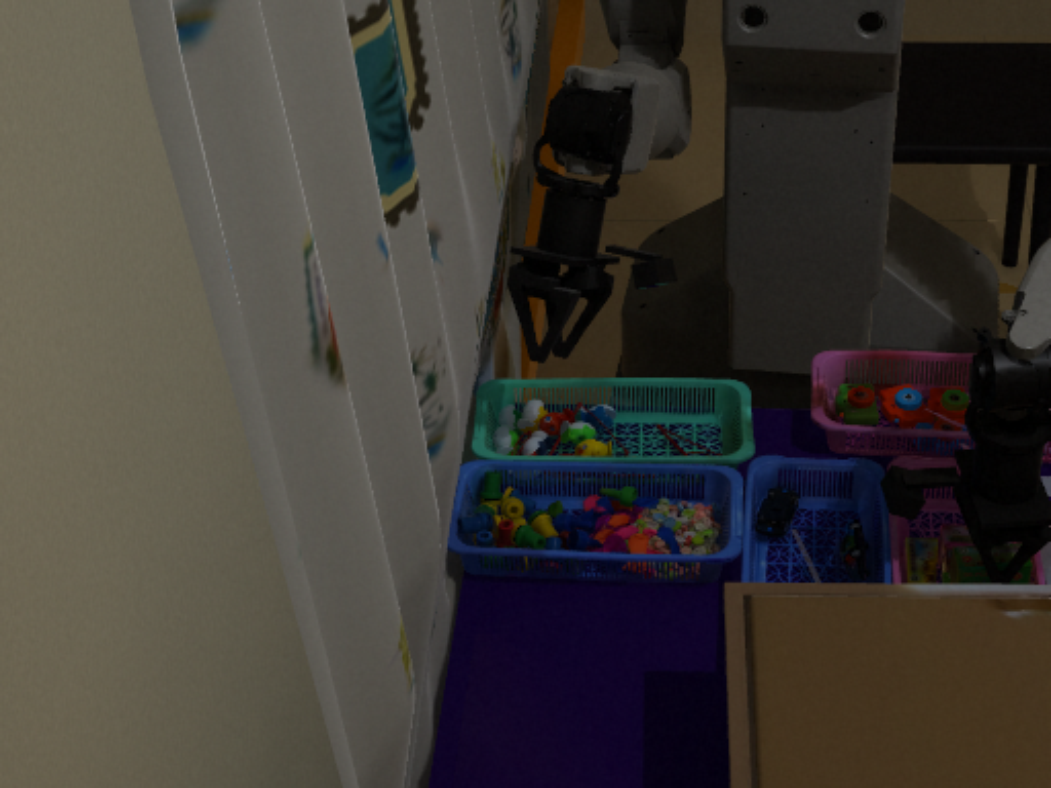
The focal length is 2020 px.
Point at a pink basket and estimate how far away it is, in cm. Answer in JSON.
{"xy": [828, 366], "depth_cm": 209.8}
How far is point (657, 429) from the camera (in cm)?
207.4
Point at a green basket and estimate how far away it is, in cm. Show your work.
Location: (733, 390)
Edges: (474, 414), (752, 425)
Size in pixels = √((752 − 474)² + (425 − 414)²) = 278 px
Actual size ≈ 27.9 cm
Distance = focal length × actual size ÷ size in pixels = 2020 × 27.9 ÷ 278 = 202.7 cm
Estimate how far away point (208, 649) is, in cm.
132.5
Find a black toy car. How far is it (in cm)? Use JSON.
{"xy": [785, 509], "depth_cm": 194.5}
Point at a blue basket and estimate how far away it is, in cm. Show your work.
Location: (871, 509)
Edges: (743, 518), (888, 520)
Size in pixels = √((888 − 743)² + (520 − 518)²) = 145 px
Actual size ≈ 13.5 cm
Distance = focal length × actual size ÷ size in pixels = 2020 × 13.5 ÷ 145 = 188.1 cm
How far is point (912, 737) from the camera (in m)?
1.542
